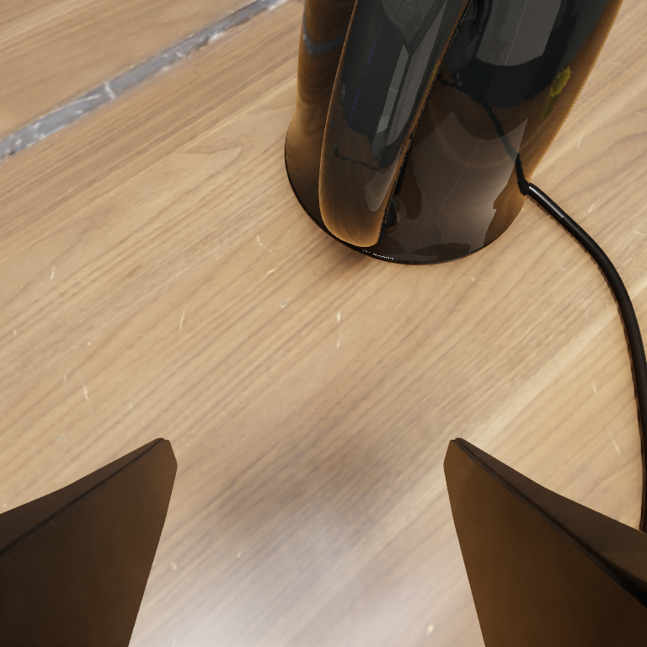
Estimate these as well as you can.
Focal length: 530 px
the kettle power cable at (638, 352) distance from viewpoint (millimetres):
327
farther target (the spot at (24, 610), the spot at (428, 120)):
spot at (428, 120)
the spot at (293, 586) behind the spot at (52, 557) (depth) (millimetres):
202
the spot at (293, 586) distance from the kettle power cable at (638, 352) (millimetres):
248
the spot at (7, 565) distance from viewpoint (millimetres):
63
